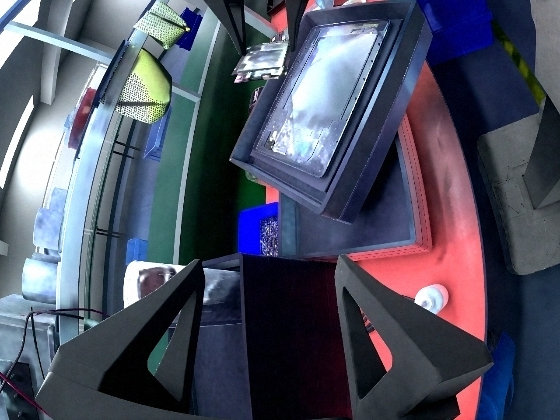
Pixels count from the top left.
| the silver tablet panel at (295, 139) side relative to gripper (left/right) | Right. |
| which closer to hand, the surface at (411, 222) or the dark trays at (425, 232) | The surface at (411, 222). |
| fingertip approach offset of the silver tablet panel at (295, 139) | 25.5 cm. |
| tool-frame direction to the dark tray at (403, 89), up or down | Up. |
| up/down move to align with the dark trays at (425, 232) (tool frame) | Down by 10.3 cm. |
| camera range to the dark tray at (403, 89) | 26.7 cm. |
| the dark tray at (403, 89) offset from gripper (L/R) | Right by 16.2 cm. |
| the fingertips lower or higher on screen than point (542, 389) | Higher. |
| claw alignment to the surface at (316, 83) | Right by 6.3 cm, up by 6.4 cm. |
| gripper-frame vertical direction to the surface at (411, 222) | Down. |
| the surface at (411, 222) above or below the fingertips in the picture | Above. |
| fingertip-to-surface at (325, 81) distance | 30.1 cm. |
